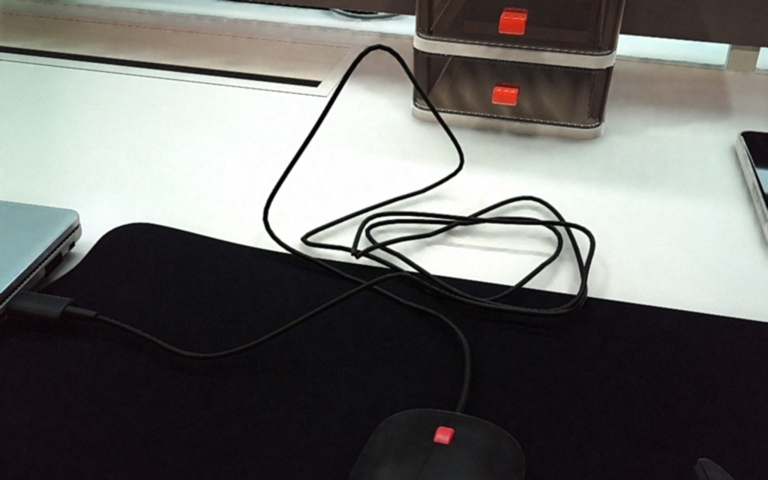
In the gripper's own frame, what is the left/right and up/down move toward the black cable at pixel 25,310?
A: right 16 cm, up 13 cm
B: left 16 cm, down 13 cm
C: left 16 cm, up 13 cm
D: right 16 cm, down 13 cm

B

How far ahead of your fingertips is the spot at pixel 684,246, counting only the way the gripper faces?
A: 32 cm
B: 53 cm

A

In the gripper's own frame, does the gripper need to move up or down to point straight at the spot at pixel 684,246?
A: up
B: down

B

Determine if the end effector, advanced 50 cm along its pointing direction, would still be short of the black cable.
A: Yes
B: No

B

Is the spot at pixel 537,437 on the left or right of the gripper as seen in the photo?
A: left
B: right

B

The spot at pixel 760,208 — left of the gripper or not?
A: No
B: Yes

A

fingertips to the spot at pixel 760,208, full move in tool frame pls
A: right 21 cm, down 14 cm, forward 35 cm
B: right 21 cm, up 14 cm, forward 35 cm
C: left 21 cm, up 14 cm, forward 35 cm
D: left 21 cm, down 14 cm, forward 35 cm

A

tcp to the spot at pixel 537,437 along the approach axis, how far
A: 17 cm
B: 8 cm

A

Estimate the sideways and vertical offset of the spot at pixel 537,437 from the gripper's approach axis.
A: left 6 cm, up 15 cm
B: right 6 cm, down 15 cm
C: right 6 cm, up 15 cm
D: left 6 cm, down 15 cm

B

